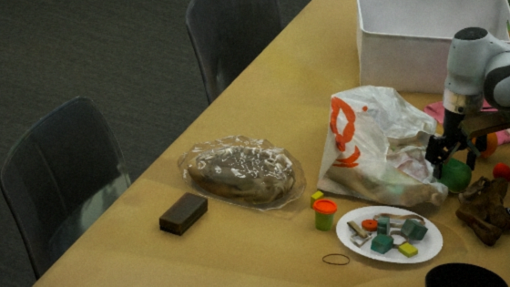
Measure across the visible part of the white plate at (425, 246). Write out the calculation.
Actual size ≈ 22.6 cm
Edge pixels: (336, 226), (442, 241)
Size in the image = √((442 − 336)² + (241 − 226)²) = 107 px
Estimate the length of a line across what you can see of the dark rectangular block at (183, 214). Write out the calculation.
Actual size ≈ 5.9 cm
Edge pixels: (173, 204), (192, 224)
Size in the image = √((192 − 173)² + (224 − 204)²) = 28 px
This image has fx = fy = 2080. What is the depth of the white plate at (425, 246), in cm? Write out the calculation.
Distance from the camera = focal length × actual size ÷ size in the image = 2080 × 22.6 ÷ 107 = 439.3 cm
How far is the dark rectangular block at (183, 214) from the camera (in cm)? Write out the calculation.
Distance from the camera = focal length × actual size ÷ size in the image = 2080 × 5.9 ÷ 28 = 438.3 cm
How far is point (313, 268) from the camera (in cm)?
429.1
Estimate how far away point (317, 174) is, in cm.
463.4
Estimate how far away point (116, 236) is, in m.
4.345
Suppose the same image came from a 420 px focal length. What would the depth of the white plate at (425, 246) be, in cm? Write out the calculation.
Distance from the camera = focal length × actual size ÷ size in the image = 420 × 22.6 ÷ 107 = 88.7 cm
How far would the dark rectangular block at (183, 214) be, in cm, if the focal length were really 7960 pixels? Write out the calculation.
Distance from the camera = focal length × actual size ÷ size in the image = 7960 × 5.9 ÷ 28 = 1677.3 cm
